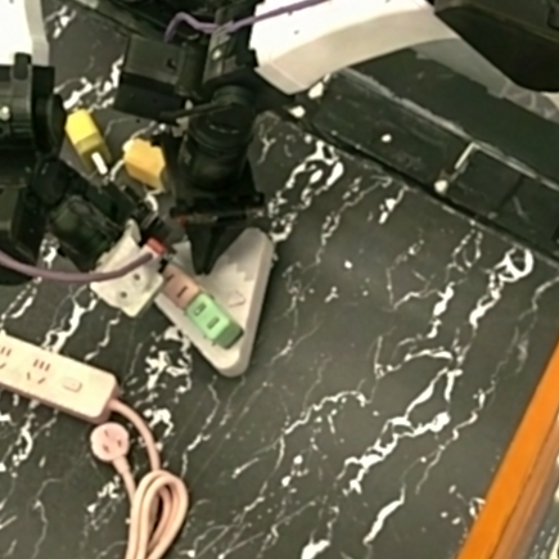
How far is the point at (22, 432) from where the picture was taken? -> 1.34 meters
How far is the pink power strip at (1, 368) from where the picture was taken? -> 1.34 meters
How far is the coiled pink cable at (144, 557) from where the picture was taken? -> 1.25 meters
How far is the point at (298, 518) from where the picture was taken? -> 1.27 meters
